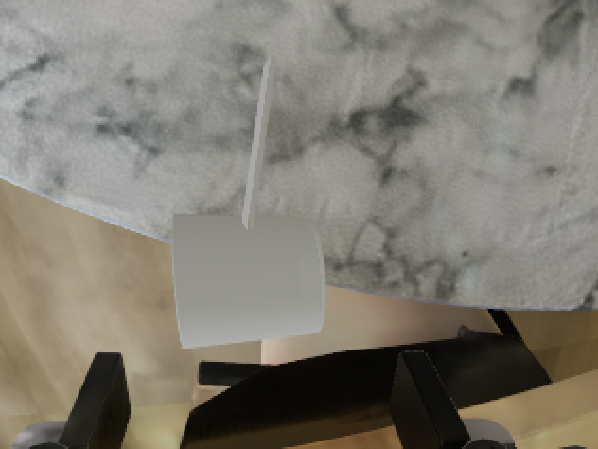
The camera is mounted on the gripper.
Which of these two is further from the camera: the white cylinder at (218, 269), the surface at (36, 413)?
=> The surface at (36, 413)
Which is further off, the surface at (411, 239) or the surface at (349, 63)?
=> The surface at (411, 239)
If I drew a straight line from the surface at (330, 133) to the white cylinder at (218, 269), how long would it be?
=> 2.6 inches
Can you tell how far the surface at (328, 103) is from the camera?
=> 7.2 inches
